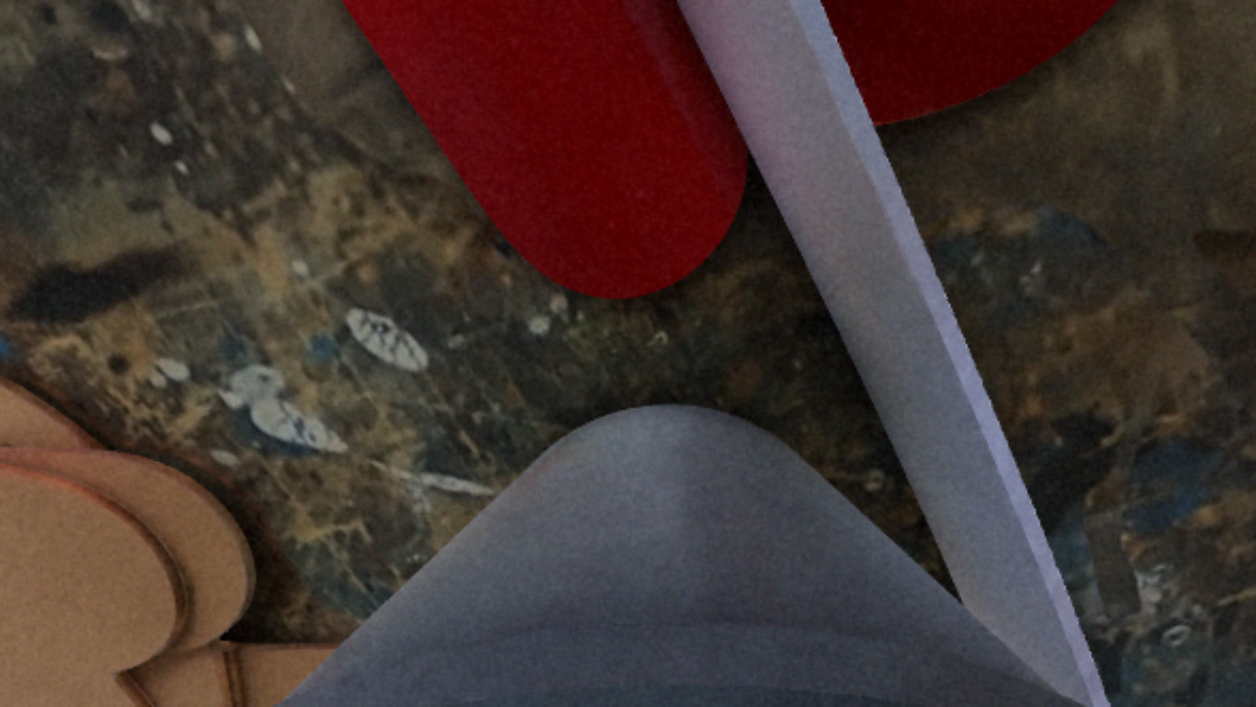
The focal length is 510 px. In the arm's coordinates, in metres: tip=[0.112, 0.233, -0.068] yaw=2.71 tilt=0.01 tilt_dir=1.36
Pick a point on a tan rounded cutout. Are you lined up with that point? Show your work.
Tan rounded cutout: at (30, 417)
Spot straight below the gripper: (662, 619)
Offset right in the image ≈ -0.163 m
Offset up in the image ≈ 0.041 m
Image right, in the arm's axes = (cos(yaw), sin(yaw)) = (cos(2.71), sin(2.71)) = (-0.908, 0.418)
Image up, in the arm's axes = (-sin(yaw), cos(yaw)) = (-0.418, -0.908)
Move = offset right * image right + offset up * image up = -0.163 * (-0.908, 0.418) + 0.041 * (-0.418, -0.908) = (0.131, -0.105) m
Target = tip + move = (0.112, 0.233) + (0.131, -0.105) = (0.243, 0.128) m
Distance to move = sqrt(0.131^2 + (-0.105)^2) = 0.168 m
Lined up (within 0.02 m)? 0.168 >= 0.02, so no
